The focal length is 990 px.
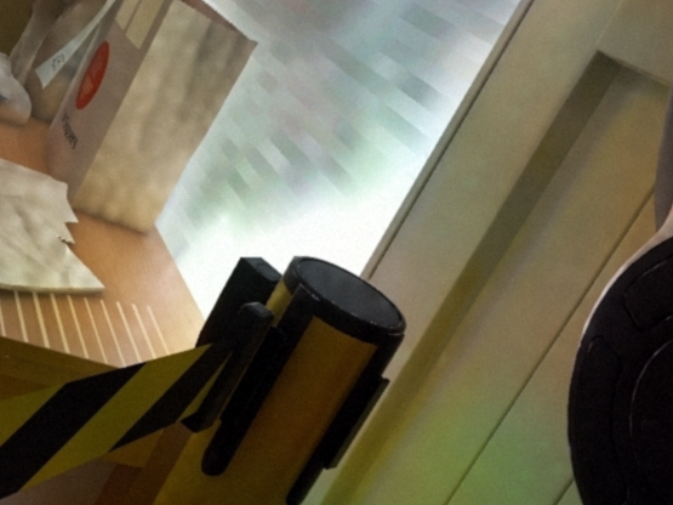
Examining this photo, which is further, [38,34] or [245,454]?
[38,34]

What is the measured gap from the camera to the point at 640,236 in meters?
0.670

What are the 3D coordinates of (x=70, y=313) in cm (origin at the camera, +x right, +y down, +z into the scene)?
(-25.4, 5.9, 94.8)

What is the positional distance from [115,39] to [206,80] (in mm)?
133

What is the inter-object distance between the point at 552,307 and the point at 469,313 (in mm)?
87

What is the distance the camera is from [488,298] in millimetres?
775

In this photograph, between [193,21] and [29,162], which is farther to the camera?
[29,162]

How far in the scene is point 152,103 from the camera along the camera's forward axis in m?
1.192

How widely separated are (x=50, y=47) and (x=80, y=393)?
121.5cm

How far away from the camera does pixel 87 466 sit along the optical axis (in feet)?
4.396

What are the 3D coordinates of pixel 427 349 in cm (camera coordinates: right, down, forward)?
(7.3, 7.8, 79.7)

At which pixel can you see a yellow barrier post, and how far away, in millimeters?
(254, 450), 458 millimeters

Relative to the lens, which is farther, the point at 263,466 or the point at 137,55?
the point at 137,55

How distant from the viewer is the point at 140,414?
38.0 cm

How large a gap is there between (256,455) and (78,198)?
2.654 feet

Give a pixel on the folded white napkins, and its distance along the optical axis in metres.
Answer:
[22, 261], 0.972 metres

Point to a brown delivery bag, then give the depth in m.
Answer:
(147, 98), 1.184 m

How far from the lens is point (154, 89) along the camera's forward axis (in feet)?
3.883

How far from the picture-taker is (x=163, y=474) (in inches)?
39.03

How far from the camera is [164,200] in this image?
4.099ft
